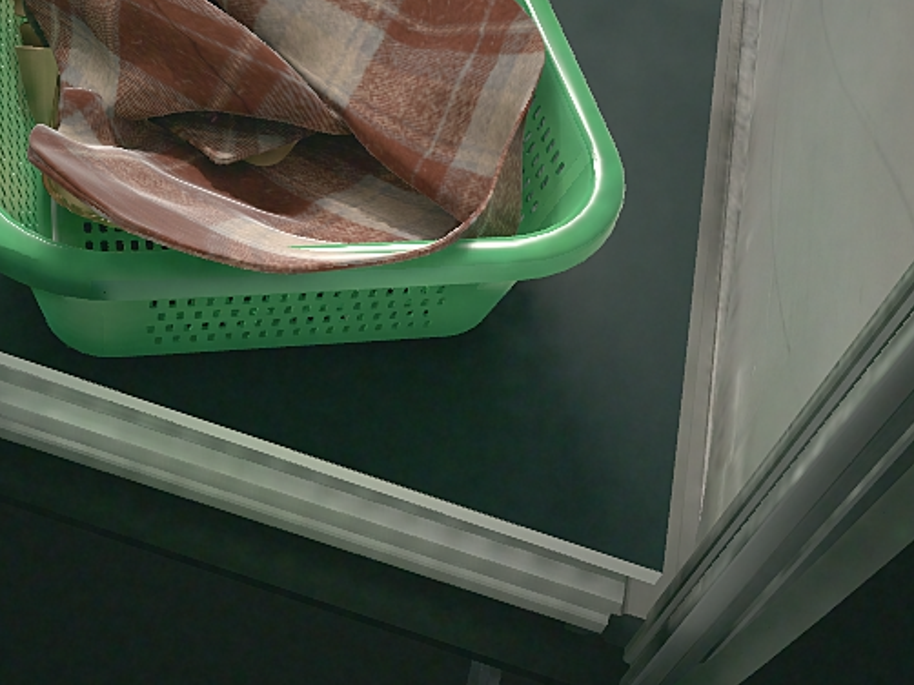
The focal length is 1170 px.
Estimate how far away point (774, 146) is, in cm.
67.4
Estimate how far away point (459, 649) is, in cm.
51.9
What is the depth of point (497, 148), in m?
0.514
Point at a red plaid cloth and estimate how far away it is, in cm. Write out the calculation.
Position in the image: (357, 31)
Edges: (60, 89), (535, 89)
Apparent size = 535 − 60 = 475 px
Real size ≈ 20.6 cm
Depth = focal length × real size ÷ apparent size = 1170 × 20.6 ÷ 475 = 50.7 cm
